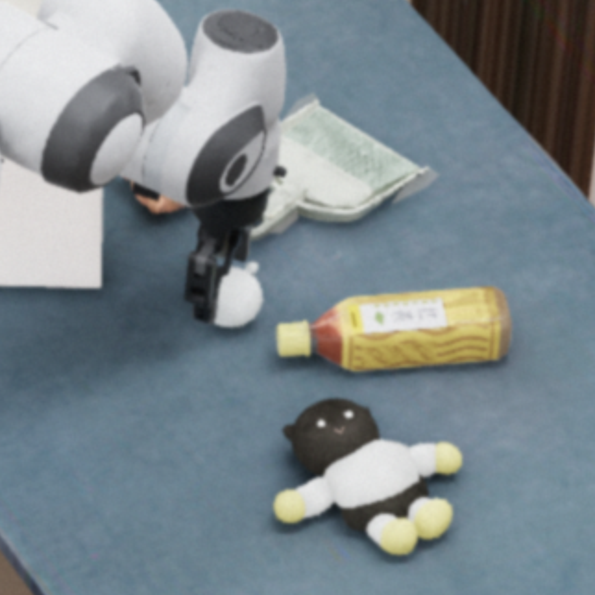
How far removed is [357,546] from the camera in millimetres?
4329

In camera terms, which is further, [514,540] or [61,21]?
[514,540]

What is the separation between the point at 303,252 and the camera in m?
4.579

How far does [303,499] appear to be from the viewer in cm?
432.8

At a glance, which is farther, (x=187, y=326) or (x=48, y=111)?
(x=187, y=326)

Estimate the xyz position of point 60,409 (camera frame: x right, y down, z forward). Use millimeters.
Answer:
(-220, 104, 4429)

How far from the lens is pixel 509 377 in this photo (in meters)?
4.477

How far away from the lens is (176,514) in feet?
14.262

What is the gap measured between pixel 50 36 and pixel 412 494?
2.271ft

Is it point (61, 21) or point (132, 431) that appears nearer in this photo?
point (61, 21)

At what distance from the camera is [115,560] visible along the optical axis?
4307 mm

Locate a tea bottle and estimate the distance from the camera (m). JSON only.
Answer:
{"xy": [392, 327], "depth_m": 4.438}

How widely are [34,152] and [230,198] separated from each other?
53.6cm

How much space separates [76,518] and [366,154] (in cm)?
53.9

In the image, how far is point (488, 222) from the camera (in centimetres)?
461.5

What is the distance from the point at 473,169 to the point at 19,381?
0.523m

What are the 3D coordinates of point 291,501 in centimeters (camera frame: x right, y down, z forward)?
(-0.6, 18.5, 432.2)

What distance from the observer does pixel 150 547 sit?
431.9 cm
